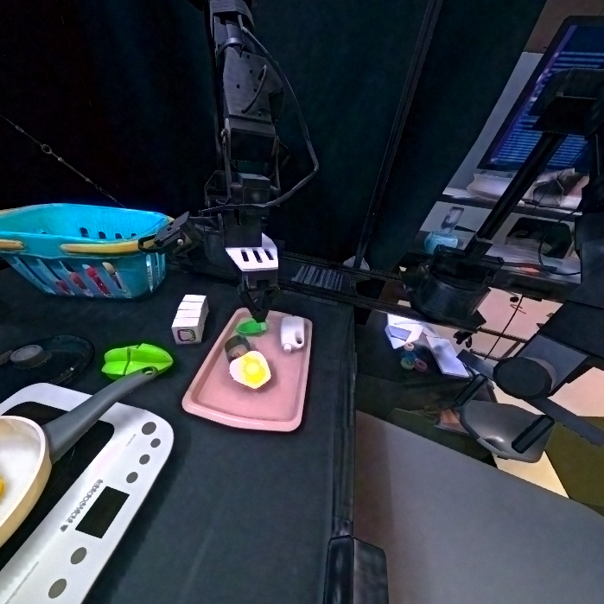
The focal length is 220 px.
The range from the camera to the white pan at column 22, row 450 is seventeen centimetres.
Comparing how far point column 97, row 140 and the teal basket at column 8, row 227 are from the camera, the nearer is the teal basket at column 8, row 227.
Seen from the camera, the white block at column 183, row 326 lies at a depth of thirty-three centimetres.
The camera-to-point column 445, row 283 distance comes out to forty-six centimetres.
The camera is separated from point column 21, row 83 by forty-five centimetres.
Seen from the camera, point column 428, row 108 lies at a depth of forty-nine centimetres.
